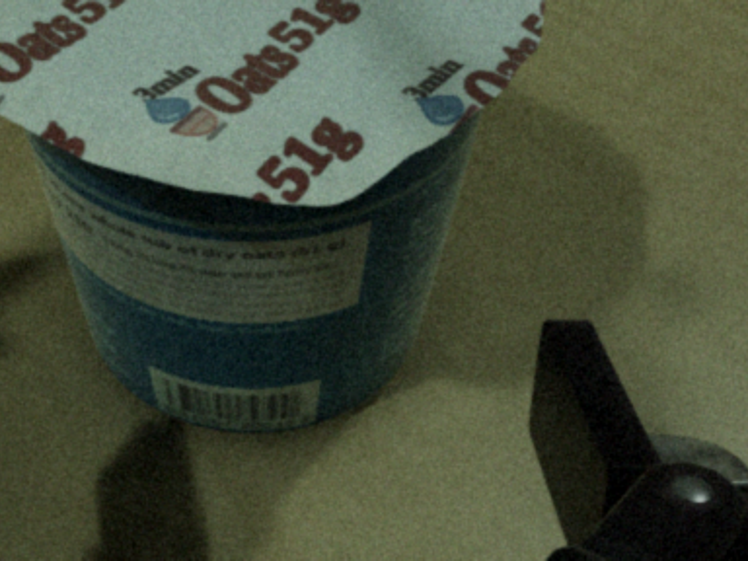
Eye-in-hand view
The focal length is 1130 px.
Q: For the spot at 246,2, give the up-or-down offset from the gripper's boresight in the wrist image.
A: 4.9 cm up
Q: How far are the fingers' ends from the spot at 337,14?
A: 5.2 cm
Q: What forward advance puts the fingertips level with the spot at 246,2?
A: 2.1 cm
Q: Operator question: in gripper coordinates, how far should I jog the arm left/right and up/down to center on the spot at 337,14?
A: 1.2 cm right; 4.8 cm up
